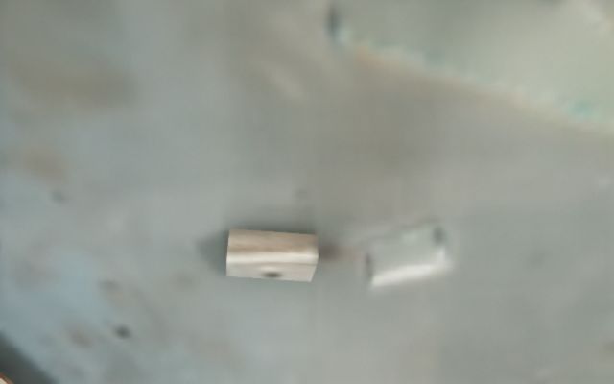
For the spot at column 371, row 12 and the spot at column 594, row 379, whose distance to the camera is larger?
spot at column 594, row 379
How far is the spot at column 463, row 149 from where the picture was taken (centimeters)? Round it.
13
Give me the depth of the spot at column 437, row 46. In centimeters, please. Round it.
12
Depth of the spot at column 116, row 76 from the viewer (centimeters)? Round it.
12
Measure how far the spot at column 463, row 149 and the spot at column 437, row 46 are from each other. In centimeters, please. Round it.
2
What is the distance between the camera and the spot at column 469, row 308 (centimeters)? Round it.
15
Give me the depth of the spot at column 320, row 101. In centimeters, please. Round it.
12
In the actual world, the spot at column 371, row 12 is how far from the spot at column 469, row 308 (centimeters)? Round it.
7
